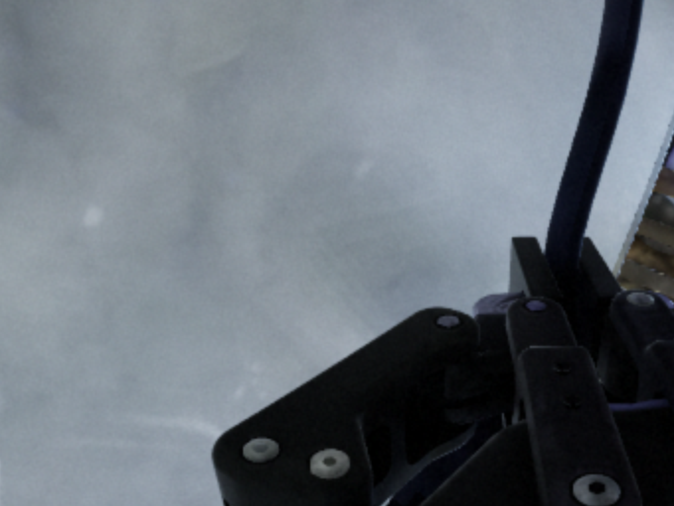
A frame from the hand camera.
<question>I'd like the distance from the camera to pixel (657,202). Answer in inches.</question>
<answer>38.6 inches.</answer>
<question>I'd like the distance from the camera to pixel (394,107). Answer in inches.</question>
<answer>10.9 inches.</answer>
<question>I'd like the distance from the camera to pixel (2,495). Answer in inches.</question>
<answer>9.7 inches.</answer>
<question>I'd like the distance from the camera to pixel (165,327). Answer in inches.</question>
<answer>10.2 inches.</answer>
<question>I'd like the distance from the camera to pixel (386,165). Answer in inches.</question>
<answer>11.3 inches.</answer>
